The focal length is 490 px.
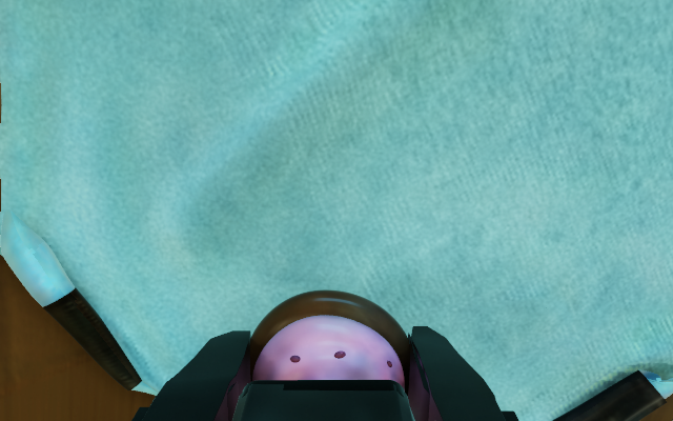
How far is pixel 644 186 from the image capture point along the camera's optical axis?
7.40 inches

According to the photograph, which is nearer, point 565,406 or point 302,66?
point 302,66

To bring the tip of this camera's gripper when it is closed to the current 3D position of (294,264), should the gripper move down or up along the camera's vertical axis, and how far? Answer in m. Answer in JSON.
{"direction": "up", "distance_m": 0.024}

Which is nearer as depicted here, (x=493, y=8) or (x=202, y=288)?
(x=493, y=8)

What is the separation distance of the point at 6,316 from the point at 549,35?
9.52 inches

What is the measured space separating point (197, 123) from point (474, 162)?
10.5 cm

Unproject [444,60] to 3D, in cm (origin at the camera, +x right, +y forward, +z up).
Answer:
(3.8, 17.5, 5.3)

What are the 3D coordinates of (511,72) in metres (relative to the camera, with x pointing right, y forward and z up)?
(0.063, 0.176, 0.050)

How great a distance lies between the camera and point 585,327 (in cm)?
20.5

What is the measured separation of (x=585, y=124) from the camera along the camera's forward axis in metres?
0.18

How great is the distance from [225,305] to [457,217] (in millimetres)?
101

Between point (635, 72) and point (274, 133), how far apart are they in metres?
0.13

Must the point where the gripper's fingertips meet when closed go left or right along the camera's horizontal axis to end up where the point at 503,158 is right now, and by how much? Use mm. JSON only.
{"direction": "right", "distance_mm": 65}

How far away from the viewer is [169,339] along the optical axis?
20.5 centimetres

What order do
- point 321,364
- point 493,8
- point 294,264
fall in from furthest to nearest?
point 294,264
point 493,8
point 321,364

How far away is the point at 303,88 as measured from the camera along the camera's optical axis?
17.4cm

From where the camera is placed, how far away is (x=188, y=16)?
0.17 meters

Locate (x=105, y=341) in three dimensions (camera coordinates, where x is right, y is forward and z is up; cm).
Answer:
(-9.4, 20.0, -5.3)

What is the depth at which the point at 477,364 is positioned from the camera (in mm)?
210

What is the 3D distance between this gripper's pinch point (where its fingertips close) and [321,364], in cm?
2.8

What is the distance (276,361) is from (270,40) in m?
0.11

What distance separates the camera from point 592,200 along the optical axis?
0.19 meters

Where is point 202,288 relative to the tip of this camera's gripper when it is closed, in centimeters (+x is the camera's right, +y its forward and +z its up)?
(-5.2, 4.8, 1.3)

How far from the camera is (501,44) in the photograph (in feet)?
0.57

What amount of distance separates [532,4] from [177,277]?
16.7 centimetres

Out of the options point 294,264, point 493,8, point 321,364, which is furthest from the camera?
point 294,264
